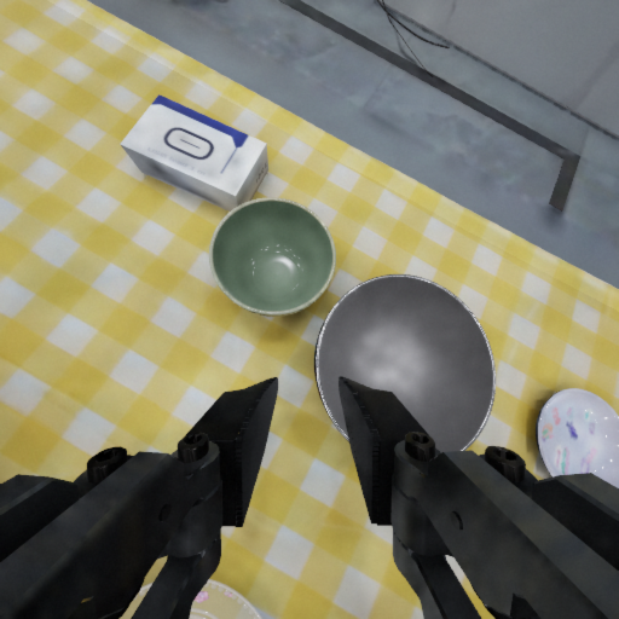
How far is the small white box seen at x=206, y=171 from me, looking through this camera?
It's 20.1 cm away.
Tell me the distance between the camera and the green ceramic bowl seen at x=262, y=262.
Maybe 21.8 cm.
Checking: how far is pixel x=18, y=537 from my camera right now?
2.6 cm, roughly.
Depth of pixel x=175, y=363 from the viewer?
Depth: 19.7 cm.
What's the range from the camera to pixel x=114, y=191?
That's 22.2 cm.
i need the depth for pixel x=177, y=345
The camera is 20.0 cm from pixel x=177, y=345.
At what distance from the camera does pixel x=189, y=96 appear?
I'd say 25.4 cm.
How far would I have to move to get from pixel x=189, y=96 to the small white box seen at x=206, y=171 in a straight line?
They're about 13.2 cm apart.
